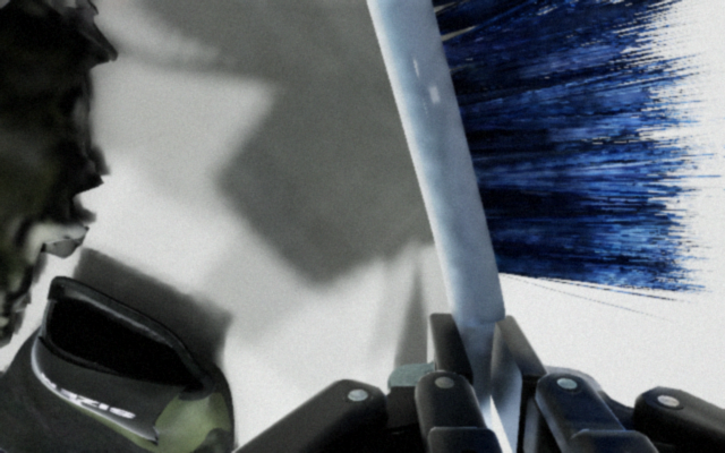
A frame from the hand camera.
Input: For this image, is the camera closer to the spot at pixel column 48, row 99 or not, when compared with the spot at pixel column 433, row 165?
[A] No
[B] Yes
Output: A
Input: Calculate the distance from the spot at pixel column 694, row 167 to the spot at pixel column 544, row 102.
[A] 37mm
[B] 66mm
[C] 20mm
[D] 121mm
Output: A
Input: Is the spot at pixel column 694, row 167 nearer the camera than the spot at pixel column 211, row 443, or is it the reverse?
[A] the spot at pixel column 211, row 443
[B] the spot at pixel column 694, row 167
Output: B
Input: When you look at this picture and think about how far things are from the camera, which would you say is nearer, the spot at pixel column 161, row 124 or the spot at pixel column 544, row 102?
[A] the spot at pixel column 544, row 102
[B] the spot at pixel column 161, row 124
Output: A
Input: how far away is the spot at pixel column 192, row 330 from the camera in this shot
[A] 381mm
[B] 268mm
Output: B
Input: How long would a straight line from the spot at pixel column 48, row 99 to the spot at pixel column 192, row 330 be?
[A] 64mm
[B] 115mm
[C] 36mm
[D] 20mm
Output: B
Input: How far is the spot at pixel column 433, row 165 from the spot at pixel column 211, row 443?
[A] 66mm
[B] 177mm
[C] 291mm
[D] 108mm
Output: B
